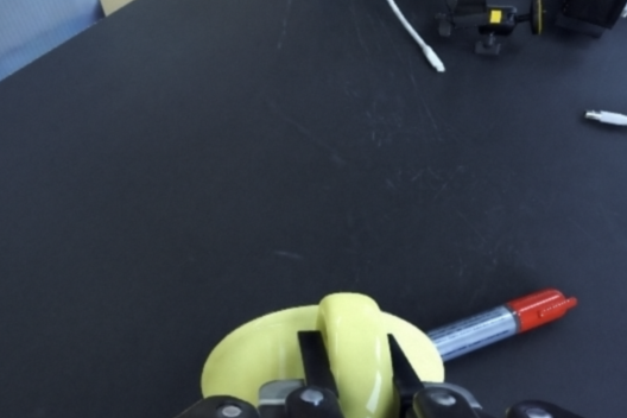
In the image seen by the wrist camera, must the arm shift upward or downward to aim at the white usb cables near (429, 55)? In the picture, up.
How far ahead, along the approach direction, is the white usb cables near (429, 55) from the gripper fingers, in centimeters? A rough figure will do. About 38 cm.
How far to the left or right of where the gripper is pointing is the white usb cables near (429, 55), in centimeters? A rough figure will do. Around 13 cm right.
